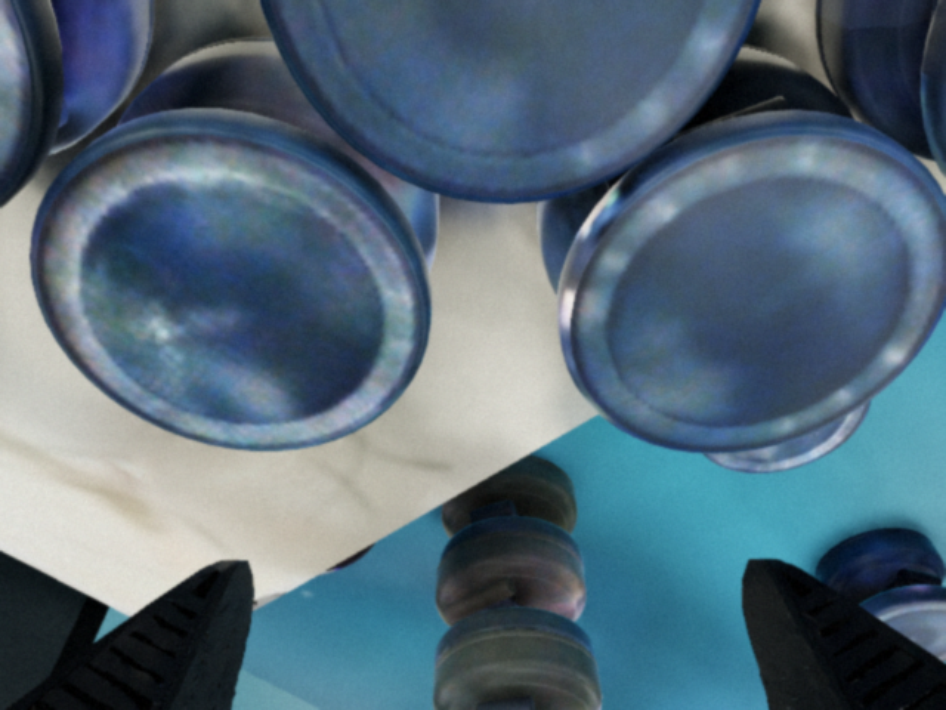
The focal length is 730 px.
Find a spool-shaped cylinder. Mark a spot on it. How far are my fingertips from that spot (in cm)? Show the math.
Where the fingertips would meet: pixel (496, 519), depth ≈ 12.0 cm
Spool-shaped cylinder: pixel (497, 561), depth ≈ 28.1 cm
Forward = object depth − fingertip depth = 28.1 − 12.0 = 16.1 cm
Right of the fingertips ≈ 0.5 cm
Down from the fingertips ≈ 5.2 cm
Total distance = √(forward² + right² + down²) = √(16.1² + 0.5² + 5.2²) = 16.9 cm
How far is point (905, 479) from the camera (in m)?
0.335
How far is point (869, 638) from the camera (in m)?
0.096
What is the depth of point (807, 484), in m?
0.337
